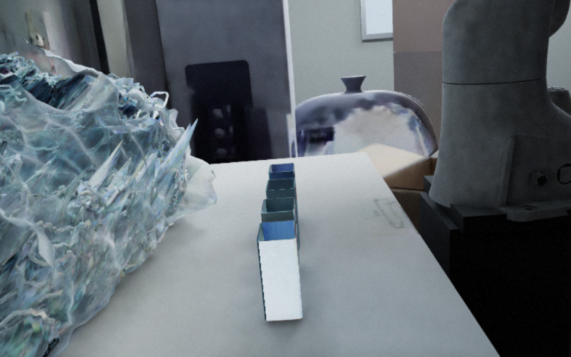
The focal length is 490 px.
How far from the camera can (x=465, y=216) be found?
0.523 metres

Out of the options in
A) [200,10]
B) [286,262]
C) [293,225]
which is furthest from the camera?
[200,10]

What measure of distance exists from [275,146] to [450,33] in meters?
0.942

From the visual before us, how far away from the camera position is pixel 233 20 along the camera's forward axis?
1368 mm

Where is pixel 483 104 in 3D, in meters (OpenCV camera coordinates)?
(0.213, -0.079, 0.528)

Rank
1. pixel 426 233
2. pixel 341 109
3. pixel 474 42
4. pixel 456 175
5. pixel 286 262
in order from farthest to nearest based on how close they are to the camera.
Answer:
pixel 341 109
pixel 426 233
pixel 456 175
pixel 474 42
pixel 286 262

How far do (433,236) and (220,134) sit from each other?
92.9 cm

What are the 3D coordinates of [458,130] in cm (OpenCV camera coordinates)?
(19.5, -5.4, 55.4)

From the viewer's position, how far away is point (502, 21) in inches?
19.68

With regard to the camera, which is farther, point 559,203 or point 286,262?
point 559,203

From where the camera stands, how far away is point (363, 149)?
1.322 m

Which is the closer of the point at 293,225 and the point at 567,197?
the point at 293,225

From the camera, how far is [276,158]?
4.807 feet

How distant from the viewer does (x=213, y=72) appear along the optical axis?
1406mm

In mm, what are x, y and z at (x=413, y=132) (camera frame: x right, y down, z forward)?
(418, -152, 1612)

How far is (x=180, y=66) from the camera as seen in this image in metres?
1.409

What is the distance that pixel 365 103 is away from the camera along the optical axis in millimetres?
1598

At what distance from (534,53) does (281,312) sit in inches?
14.72

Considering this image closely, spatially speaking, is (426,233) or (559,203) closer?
(559,203)

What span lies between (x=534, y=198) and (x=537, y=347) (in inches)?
7.25

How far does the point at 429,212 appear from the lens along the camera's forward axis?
0.629 metres

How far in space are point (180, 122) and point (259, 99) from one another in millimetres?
246

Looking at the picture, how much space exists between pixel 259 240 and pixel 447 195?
28.8 centimetres
